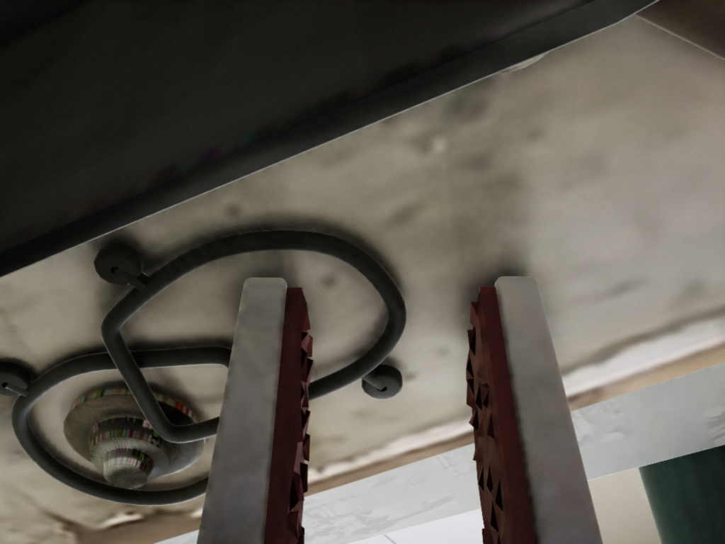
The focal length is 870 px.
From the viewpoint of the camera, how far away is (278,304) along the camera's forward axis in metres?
0.108

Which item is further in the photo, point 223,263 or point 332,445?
point 332,445

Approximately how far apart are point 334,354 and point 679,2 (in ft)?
0.229

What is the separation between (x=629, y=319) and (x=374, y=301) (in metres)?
0.036

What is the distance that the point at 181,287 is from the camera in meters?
0.117

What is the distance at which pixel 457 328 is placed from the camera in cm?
12.2

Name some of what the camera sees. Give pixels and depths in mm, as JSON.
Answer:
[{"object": "thin rubber ring seal", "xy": [15, 381], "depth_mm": 127}]

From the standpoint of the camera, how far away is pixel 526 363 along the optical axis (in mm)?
101

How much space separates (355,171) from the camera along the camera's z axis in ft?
0.339

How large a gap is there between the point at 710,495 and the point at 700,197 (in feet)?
2.387

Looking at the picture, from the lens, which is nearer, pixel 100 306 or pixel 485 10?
pixel 485 10

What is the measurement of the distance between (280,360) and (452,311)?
0.094 feet

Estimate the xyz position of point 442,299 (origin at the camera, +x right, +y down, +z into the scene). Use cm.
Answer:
(1.1, 0.4, 11.8)

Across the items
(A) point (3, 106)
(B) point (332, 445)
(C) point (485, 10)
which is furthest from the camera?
(B) point (332, 445)

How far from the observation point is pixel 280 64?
0.060 metres

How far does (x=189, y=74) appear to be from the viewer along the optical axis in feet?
0.216

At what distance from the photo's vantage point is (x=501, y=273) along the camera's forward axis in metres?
0.115

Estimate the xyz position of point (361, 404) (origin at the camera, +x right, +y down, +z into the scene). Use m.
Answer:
(0.000, 0.021, 0.134)
